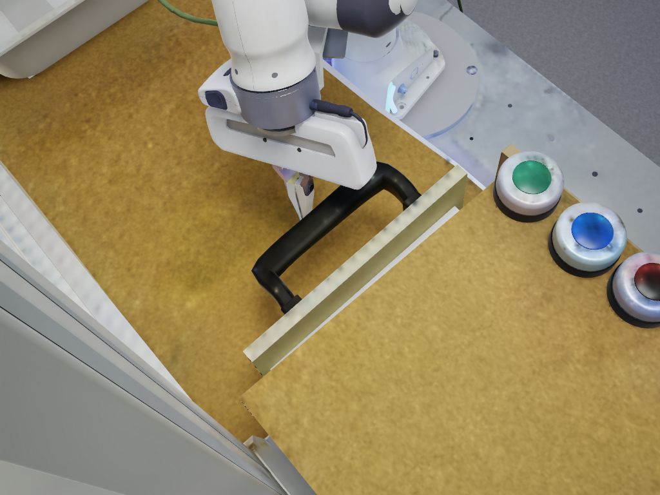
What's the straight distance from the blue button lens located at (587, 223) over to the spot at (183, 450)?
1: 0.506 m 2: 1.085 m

1

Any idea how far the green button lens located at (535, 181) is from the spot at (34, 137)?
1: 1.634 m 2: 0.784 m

2

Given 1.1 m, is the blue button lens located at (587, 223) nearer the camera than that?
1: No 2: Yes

2

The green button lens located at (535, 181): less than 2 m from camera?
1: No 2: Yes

2

